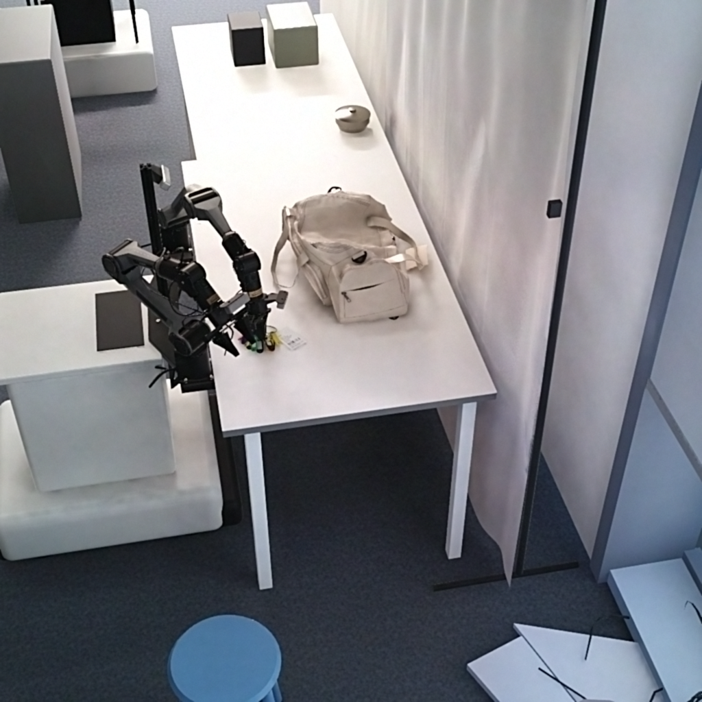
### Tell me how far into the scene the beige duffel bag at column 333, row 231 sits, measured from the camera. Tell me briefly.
Approximately 10.8 ft.

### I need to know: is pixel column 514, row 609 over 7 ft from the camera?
yes

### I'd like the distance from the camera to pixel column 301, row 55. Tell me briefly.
It's 14.2 ft away.

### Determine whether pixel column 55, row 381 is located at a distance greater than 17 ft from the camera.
no

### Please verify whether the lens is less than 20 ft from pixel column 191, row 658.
yes

